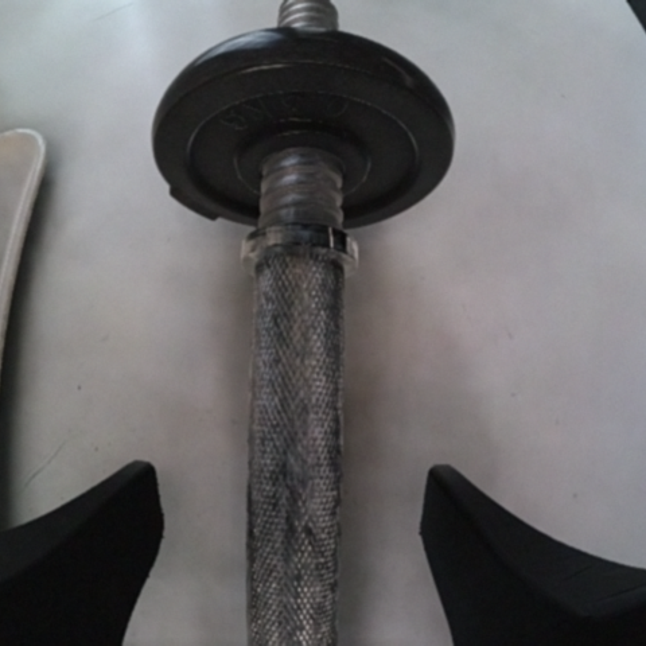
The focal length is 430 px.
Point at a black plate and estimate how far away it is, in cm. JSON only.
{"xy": [240, 125], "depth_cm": 10.8}
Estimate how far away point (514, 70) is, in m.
0.225
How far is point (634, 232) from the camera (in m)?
0.186
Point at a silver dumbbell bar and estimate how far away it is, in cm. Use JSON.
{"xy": [306, 587], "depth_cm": 9.0}
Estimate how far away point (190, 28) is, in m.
0.224
